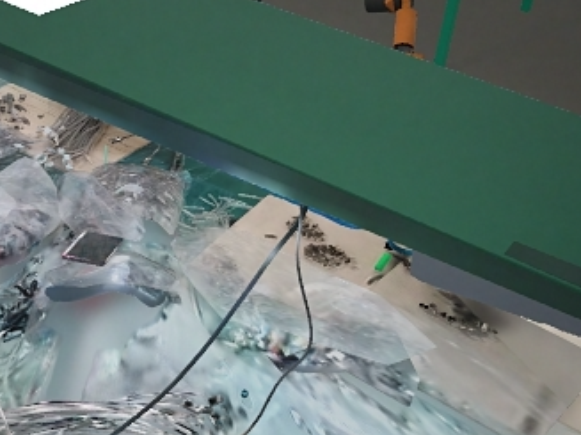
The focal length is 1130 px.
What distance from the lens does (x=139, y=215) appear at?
210.4 centimetres

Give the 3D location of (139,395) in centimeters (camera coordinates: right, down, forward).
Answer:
(-22.9, 27.0, 169.6)

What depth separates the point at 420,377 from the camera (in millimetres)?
1820

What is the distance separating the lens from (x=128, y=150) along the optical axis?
7.732 feet

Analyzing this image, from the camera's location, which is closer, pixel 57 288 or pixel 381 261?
pixel 57 288

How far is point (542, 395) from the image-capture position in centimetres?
182.3

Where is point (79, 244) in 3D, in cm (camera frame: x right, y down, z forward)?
(-36.4, 4.6, 192.7)

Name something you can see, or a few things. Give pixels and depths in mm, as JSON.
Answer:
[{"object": "loose cables", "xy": [87, 416], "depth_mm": 1634}]

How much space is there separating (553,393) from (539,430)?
0.10 m

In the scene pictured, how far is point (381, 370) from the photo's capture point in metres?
1.82

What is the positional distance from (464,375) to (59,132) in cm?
100.2

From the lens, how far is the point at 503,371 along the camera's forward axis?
6.104ft

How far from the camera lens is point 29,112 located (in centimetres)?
243.9

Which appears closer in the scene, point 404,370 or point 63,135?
point 404,370

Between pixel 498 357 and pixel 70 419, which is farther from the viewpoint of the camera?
pixel 498 357

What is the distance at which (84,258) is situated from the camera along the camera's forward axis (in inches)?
72.97

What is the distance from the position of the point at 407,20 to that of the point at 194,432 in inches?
44.68

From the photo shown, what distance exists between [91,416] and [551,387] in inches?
29.13
